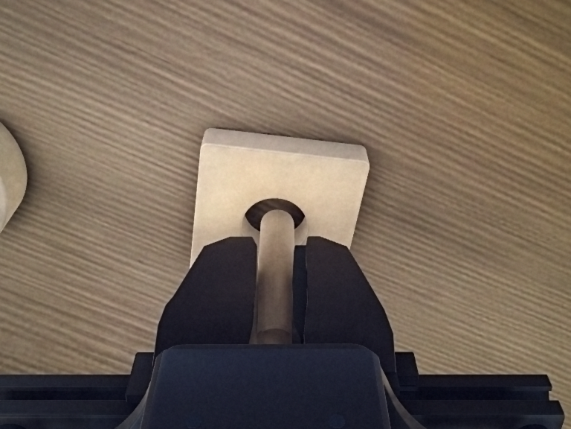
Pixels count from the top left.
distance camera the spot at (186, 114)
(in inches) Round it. About 7 in.
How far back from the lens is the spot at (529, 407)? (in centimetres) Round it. About 12 cm.
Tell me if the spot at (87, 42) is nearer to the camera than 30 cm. Yes.
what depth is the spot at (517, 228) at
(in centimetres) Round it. About 19 cm.
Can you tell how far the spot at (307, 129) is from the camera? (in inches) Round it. About 7 in.
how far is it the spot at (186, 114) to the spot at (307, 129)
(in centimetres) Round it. About 3 cm.
